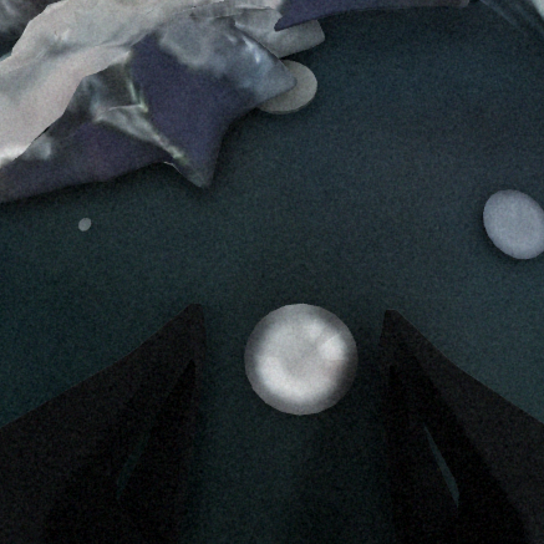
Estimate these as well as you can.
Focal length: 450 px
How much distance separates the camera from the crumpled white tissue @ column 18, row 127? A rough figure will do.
13 cm.
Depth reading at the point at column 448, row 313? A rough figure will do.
13 cm.
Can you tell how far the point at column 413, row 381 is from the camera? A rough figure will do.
8 cm.
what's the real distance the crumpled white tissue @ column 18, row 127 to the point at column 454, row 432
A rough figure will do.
16 cm.
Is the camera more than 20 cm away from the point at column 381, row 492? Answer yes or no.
No.
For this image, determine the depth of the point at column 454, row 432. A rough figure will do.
6 cm.
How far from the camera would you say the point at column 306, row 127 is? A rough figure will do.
15 cm.
